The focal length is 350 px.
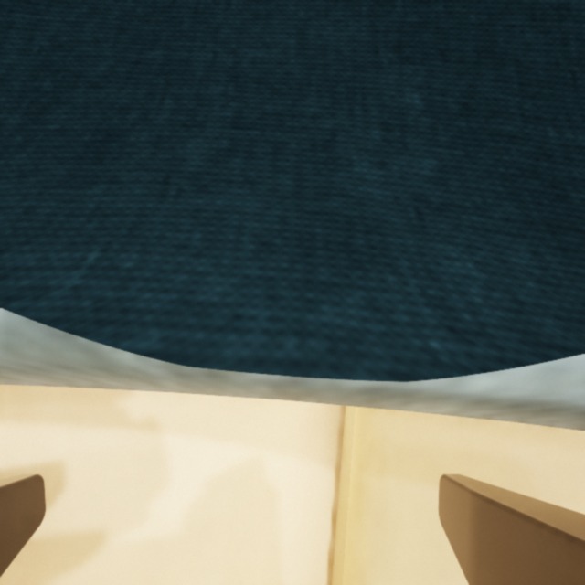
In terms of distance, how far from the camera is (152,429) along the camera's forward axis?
145 millimetres

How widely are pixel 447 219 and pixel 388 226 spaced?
0.53 inches

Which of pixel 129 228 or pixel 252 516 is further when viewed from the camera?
pixel 252 516

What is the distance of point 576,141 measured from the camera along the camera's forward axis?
0.090 m

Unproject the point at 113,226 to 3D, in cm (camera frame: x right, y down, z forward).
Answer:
(-3.5, -1.3, 7.0)

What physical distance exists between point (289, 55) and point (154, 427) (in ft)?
0.468

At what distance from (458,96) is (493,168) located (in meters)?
0.025

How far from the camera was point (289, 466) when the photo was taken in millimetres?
183

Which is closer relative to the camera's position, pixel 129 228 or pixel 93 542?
pixel 129 228

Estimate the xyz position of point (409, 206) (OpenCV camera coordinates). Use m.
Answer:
(0.025, -0.019, 0.077)

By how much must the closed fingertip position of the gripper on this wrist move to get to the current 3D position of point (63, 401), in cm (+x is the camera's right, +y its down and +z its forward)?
(-7.2, -0.4, 5.1)

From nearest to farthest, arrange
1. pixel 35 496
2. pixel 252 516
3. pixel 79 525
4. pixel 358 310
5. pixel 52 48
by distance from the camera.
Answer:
pixel 358 310 → pixel 35 496 → pixel 52 48 → pixel 79 525 → pixel 252 516

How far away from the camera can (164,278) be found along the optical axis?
0.192 feet

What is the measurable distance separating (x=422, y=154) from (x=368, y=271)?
0.141 feet

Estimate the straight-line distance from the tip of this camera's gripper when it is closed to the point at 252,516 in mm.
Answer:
112

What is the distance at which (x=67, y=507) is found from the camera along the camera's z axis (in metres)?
0.127

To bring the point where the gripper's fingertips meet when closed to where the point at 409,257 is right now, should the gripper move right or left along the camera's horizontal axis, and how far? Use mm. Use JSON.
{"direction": "right", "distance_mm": 33}

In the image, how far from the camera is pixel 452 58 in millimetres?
99

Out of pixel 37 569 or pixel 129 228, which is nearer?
pixel 129 228

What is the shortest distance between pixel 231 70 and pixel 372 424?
164 mm

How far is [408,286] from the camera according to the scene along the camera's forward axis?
6.0 cm

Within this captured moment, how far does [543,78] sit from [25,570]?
8.75 inches

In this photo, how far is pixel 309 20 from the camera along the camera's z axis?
0.106 meters

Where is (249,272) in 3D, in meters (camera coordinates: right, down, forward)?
(-0.007, -0.003, 0.060)

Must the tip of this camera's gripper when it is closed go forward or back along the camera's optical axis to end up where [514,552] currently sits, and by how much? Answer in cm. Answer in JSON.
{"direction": "back", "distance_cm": 2.5}

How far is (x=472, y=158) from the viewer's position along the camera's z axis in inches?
3.40

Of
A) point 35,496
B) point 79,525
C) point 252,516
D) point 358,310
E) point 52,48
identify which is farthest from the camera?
point 252,516
